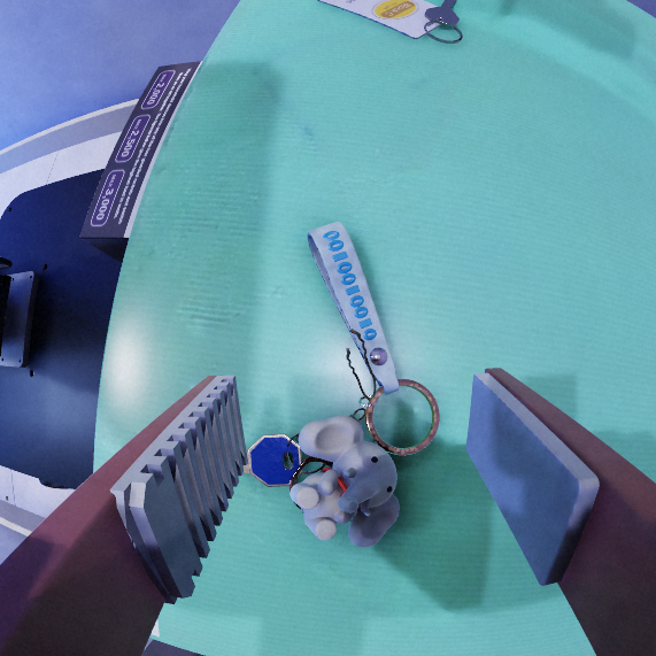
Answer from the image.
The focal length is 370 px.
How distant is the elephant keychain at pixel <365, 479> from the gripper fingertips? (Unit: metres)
About 0.058 m.

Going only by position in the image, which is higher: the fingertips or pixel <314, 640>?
The fingertips.

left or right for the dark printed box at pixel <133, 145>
Left.

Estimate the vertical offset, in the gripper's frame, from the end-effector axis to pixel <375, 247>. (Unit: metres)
Up: 0.037 m.

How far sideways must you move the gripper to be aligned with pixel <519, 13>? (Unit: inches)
Right: 5.4 in.

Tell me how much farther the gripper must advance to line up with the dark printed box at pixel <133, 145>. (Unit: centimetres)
About 12.6 cm.

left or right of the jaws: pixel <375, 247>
Right.

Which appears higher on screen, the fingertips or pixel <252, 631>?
The fingertips.

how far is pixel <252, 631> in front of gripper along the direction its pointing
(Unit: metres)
About 0.031 m.

